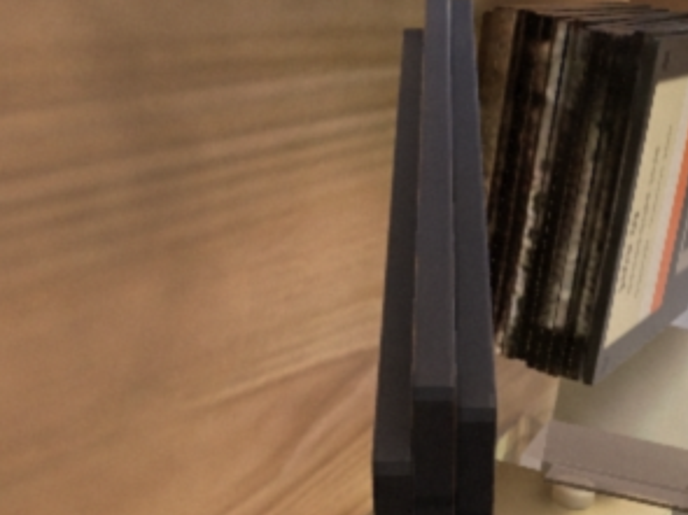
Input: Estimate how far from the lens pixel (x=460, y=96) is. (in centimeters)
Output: It's about 13.4 cm away.
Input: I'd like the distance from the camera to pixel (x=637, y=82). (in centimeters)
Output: Somewhere near 28.4 cm.
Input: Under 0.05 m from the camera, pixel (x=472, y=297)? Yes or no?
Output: No
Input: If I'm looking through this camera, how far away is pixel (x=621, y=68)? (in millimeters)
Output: About 286 mm.
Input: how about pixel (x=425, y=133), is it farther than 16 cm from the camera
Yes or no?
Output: No
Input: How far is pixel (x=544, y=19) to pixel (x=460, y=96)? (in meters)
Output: Roughly 0.167 m.
